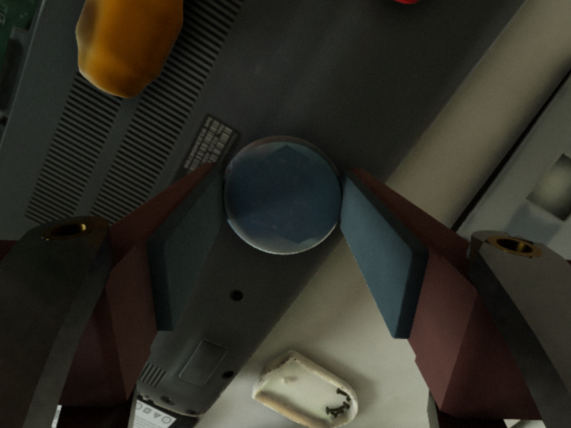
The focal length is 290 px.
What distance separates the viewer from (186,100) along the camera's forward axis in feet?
0.366

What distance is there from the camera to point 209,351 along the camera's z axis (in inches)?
6.10

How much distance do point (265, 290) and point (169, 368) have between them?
0.072 meters

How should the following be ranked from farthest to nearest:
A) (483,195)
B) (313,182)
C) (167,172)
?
(483,195) > (167,172) > (313,182)

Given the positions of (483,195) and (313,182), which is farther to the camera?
(483,195)

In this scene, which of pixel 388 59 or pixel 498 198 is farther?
pixel 498 198

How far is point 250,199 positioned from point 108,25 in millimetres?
65

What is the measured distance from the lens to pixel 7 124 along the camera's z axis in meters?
0.114

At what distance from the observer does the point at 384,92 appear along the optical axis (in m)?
0.111

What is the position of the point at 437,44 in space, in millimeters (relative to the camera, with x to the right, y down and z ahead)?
(56, -62, 106)

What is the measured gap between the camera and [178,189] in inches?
2.87

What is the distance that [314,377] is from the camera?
0.196 metres

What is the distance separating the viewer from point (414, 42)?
0.345 ft

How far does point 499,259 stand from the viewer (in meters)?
0.037

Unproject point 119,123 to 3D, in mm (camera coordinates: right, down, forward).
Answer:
(-67, -36, 114)

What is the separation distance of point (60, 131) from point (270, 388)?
0.190 metres

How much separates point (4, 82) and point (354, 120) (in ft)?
0.454
